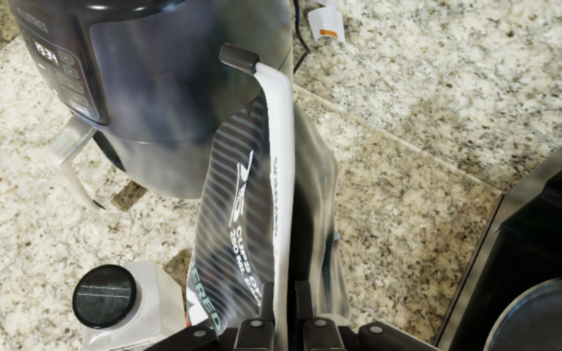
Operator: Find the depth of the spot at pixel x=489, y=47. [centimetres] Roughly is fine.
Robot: Along the camera's viewing axis, the spot at pixel x=489, y=47 is 43 cm out.
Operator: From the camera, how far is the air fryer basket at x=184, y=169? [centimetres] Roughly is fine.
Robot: The air fryer basket at x=184, y=169 has a depth from the camera of 47 cm.
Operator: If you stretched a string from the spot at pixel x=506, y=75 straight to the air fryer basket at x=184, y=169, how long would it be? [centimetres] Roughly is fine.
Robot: A straight line from the spot at pixel x=506, y=75 to the air fryer basket at x=184, y=169 would be 36 cm long.
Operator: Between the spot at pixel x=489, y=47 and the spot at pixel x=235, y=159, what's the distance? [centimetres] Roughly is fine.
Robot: The Euclidean distance from the spot at pixel x=489, y=47 to the spot at pixel x=235, y=159 measures 31 cm.
